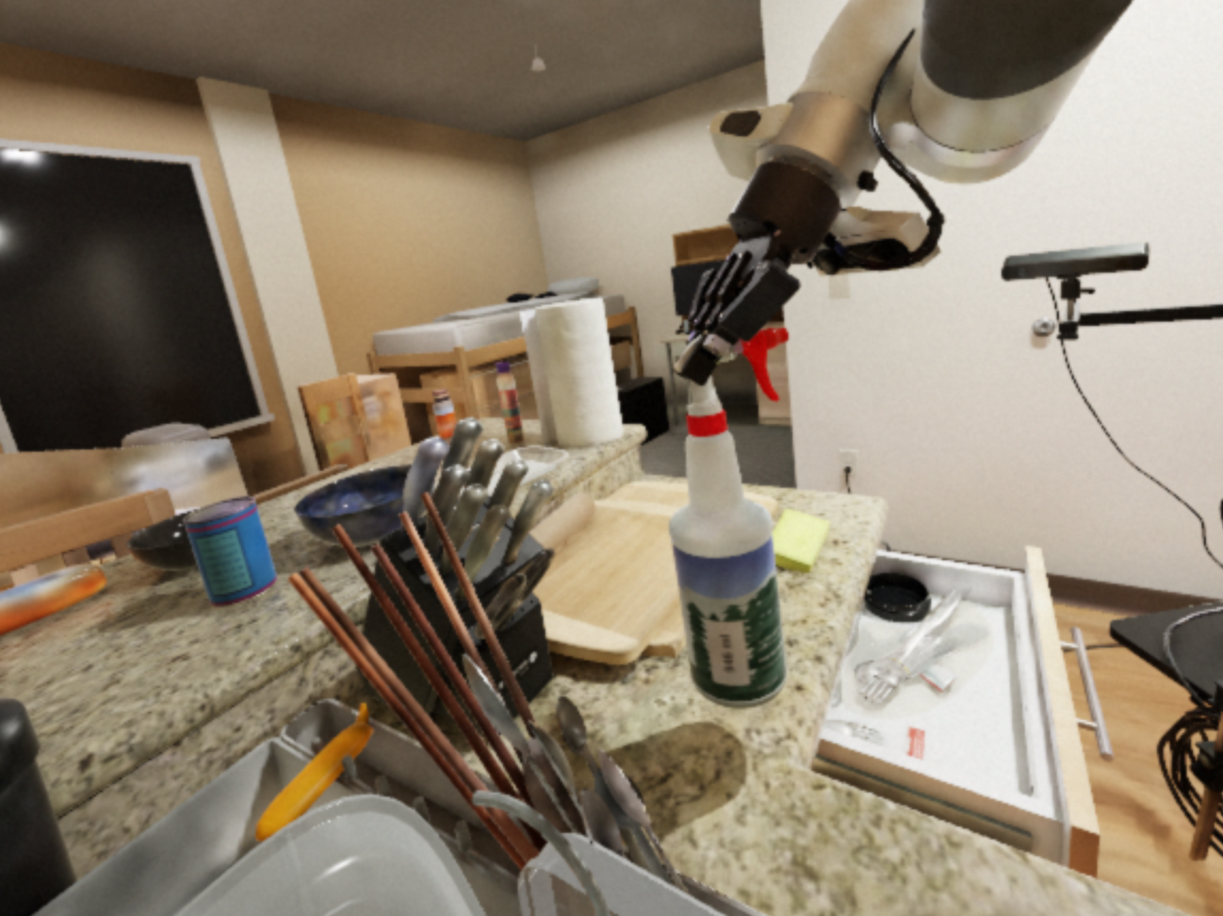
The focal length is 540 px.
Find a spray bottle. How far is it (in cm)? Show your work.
Position in the image: (725, 563)
Endpoints: (710, 436), (742, 709)
Apparent size = sqrt((742 - 710)**2 + (709 - 436)**2) = 275 px
Real size ~ 22.8 cm
Depth = focal length * real size / apparent size = 540 * 22.8 / 275 = 44.8 cm
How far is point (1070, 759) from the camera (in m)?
0.483
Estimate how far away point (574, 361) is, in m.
1.014
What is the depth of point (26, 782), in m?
0.354
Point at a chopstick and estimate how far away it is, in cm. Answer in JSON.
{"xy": [471, 699], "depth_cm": 32.1}
